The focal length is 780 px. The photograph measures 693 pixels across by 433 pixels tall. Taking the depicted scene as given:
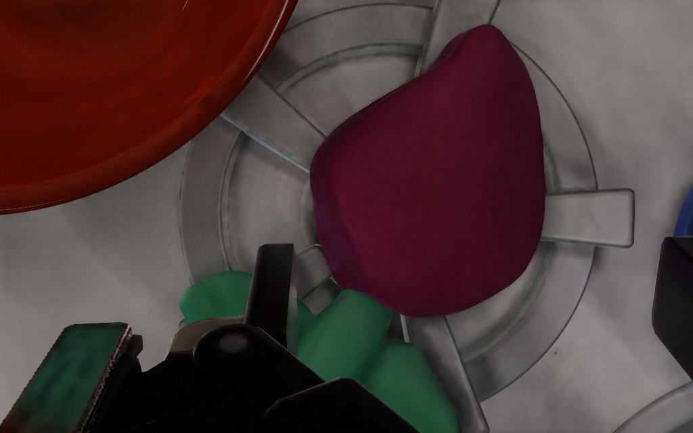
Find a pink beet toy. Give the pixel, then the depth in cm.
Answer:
(432, 204), 19.5 cm

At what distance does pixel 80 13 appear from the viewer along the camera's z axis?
0.22 metres

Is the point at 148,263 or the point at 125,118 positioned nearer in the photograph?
the point at 125,118

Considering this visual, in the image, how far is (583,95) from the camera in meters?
0.26

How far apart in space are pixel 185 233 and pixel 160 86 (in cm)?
4.9

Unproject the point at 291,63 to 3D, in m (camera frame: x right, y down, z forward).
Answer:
(-0.017, -0.047, 0.241)

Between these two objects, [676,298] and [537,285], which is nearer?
[676,298]

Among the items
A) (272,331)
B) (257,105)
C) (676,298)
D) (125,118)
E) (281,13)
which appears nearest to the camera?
(272,331)

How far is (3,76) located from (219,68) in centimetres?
7.5

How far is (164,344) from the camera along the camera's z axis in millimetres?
251

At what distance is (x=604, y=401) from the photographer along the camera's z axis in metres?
0.25

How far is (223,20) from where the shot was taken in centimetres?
20.9

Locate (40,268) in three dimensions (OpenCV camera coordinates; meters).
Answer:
(-0.098, 0.017, 0.250)

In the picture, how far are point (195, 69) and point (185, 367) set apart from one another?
109 mm

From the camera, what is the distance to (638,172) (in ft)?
0.84

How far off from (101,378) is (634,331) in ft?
0.66

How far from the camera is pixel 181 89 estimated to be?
0.20 meters

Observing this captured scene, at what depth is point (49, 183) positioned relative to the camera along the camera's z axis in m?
0.17
